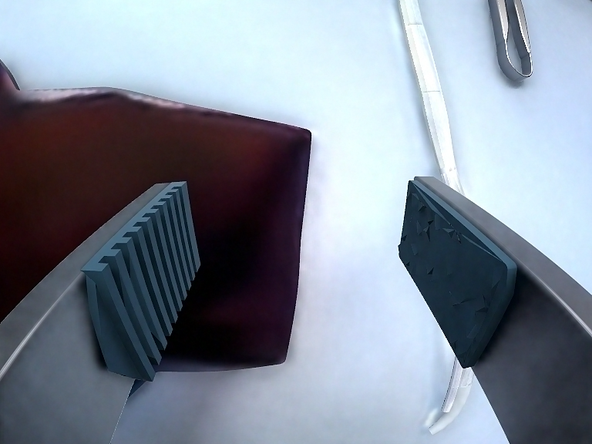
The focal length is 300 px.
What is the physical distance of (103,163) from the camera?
0.106 metres

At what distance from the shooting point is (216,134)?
0.369 ft

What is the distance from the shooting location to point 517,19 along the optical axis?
0.112 metres

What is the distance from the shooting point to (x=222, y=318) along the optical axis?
0.114 meters

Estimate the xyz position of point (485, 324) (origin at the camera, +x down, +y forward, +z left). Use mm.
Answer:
(16, 39, -30)

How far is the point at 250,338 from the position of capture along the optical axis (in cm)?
11.6

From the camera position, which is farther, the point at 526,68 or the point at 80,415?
the point at 526,68

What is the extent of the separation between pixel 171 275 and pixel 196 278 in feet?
0.179

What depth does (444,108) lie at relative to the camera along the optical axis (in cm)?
11.4

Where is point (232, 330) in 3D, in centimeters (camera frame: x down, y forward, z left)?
(4.4, 11.5, 2.6)

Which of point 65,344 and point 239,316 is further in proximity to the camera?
point 239,316

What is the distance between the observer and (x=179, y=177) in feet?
0.359

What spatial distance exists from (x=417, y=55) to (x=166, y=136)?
4.58 inches

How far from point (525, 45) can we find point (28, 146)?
26.7 centimetres

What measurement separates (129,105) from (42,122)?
2.10 inches

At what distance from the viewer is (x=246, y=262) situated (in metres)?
0.114

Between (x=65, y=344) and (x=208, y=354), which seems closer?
(x=65, y=344)
